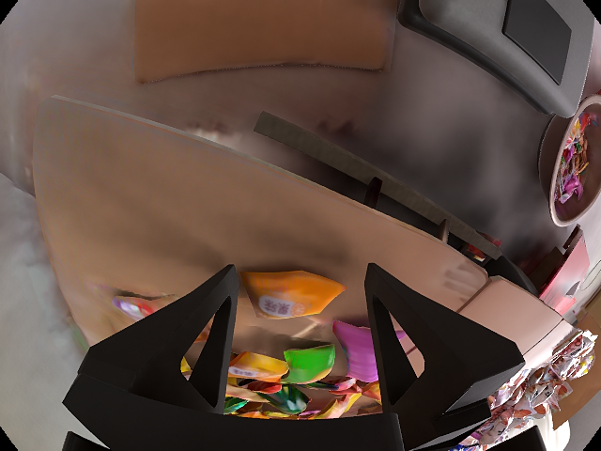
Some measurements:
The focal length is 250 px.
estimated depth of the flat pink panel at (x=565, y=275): 613 mm
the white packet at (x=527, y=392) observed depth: 264 mm
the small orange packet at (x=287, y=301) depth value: 120 mm
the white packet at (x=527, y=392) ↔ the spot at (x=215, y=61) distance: 954 mm
